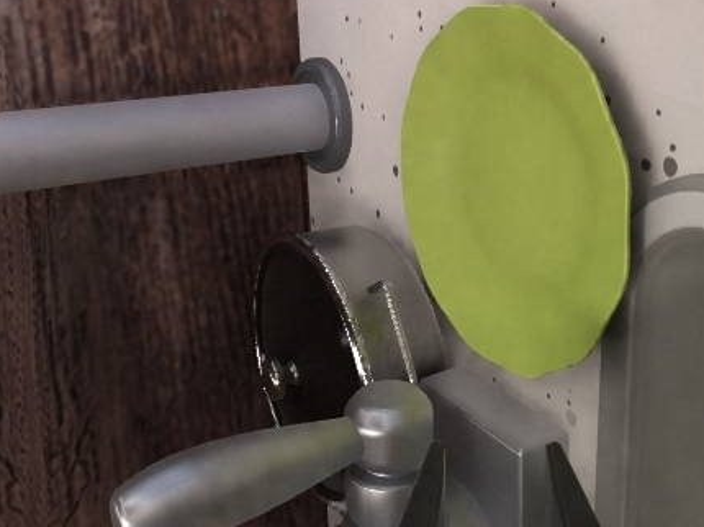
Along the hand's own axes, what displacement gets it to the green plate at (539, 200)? Right by 1.4 cm, up by 3.5 cm, forward by 6.5 cm.
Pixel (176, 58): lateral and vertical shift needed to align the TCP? Left by 11.4 cm, up by 5.7 cm.
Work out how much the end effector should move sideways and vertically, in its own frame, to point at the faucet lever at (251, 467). Left by 5.6 cm, down by 1.9 cm.
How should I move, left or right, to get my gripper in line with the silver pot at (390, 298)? Left.
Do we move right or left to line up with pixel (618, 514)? Right.
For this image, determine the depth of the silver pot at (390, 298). Approximately 26.0 cm.
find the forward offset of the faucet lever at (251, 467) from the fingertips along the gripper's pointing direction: Approximately 2.8 cm.
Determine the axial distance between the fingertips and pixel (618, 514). Approximately 3.6 cm.
